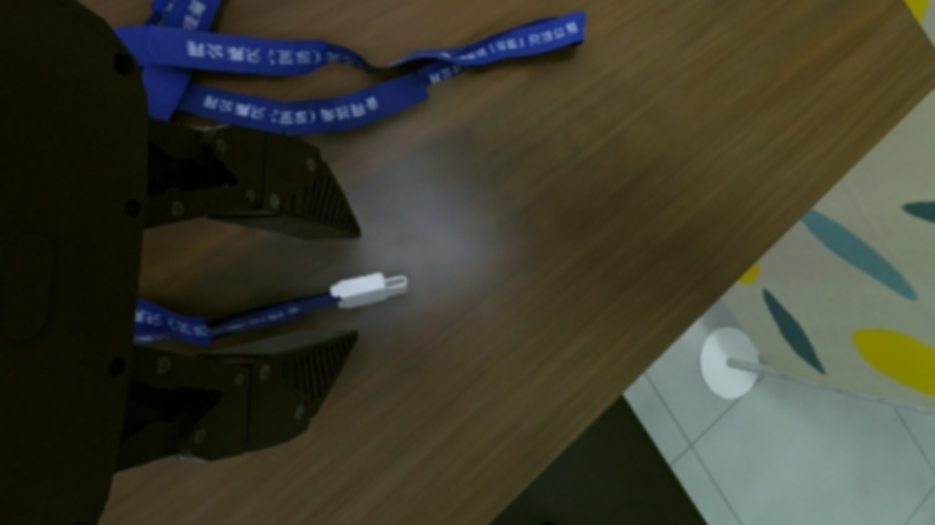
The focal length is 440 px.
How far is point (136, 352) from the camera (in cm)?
8.7
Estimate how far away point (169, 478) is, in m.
0.23
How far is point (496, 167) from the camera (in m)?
0.30
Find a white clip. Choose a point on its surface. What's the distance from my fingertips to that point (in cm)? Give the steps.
Where the fingertips would meet: at (330, 284), depth ≈ 20.3 cm
White clip: at (369, 294), depth ≈ 24.6 cm
Ahead = object depth - fingertip depth = 24.6 - 20.3 = 4.3 cm
Right of the fingertips ≈ 0.5 cm
Down from the fingertips ≈ 1.2 cm
Total distance = √(ahead² + right² + down²) = √(4.3² + 0.5² + 1.2²) = 4.5 cm
